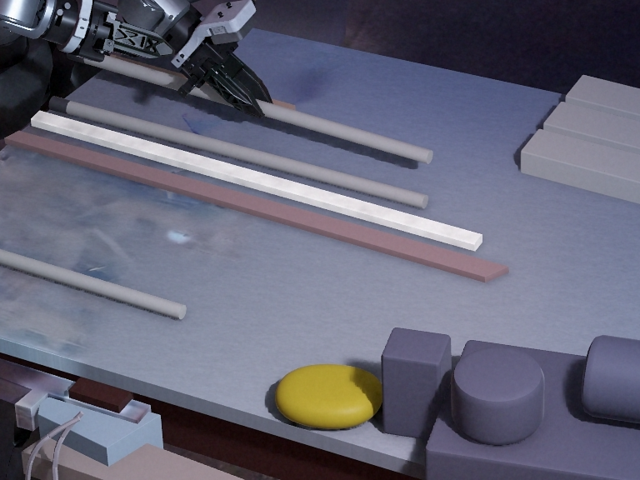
**Question:** What's the 3D distance the yellow flattened ellipsoid at (327,394) to the spot at (622,421)?
**Answer:** ~30cm

**Question:** Where along the depth axis is the white lath at (365,212), counting from the camera?
**Answer:** ~343cm

**Question:** Judging from the image, how far is the white lath at (365,212) from the dusty-pink strip at (102,162)?
**Answer:** ~31cm

**Question:** For the spot at (266,75) and the yellow flattened ellipsoid at (327,394), whose distance to the camera is larger?
**Answer:** the spot at (266,75)

